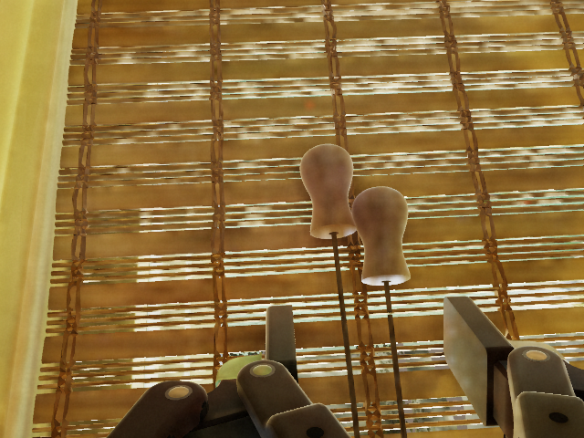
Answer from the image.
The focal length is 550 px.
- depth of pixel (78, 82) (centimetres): 22.4
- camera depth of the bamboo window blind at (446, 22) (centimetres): 23.9
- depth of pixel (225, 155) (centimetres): 21.3
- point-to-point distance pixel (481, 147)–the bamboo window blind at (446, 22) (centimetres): 6.2
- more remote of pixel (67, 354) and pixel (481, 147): pixel (481, 147)
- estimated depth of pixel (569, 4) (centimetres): 24.3
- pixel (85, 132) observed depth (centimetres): 21.5
